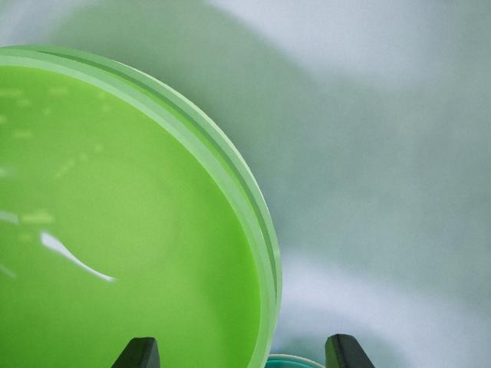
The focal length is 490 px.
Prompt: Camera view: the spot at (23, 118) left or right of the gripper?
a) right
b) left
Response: b)

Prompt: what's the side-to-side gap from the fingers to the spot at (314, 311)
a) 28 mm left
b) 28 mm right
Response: b)

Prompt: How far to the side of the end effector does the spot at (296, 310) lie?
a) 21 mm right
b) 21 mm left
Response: a)

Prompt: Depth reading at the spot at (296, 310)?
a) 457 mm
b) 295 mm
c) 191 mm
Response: c)

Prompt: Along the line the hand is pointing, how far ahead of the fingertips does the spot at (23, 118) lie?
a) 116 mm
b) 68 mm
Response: b)

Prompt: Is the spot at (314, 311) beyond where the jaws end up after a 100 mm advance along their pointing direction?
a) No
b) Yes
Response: a)

